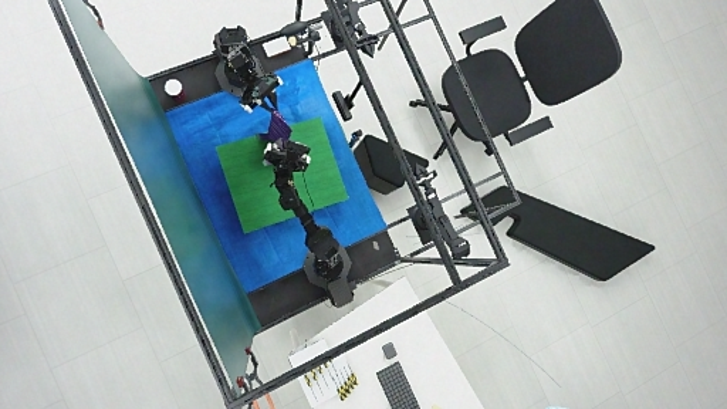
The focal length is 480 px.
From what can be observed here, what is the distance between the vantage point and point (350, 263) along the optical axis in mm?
2155

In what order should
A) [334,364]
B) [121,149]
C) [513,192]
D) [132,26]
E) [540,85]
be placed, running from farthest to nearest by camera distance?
1. [132,26]
2. [540,85]
3. [513,192]
4. [334,364]
5. [121,149]

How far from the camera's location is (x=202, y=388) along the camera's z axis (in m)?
2.695

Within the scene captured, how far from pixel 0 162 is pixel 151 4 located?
122.6 centimetres

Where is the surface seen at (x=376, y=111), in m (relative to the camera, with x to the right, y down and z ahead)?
(0.034, -0.236, 1.215)

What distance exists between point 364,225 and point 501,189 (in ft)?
4.010

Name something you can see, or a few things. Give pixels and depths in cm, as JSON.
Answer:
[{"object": "tool tray", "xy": [340, 365], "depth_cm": 212.2}, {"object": "keyboard", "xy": [399, 394], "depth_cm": 217.4}]

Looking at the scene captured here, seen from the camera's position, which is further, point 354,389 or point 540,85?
point 540,85

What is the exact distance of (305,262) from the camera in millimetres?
2119

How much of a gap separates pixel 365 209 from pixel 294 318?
0.982 meters

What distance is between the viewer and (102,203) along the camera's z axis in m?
2.698

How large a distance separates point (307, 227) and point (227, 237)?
59.3cm

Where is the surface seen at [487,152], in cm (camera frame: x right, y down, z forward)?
(81.5, -34.0, 314.1)

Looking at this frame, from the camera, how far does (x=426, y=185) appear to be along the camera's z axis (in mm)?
2014

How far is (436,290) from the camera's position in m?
3.011

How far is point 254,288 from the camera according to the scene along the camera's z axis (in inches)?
81.74

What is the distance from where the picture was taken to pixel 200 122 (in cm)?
212.5

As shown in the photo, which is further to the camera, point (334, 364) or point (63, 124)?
point (63, 124)
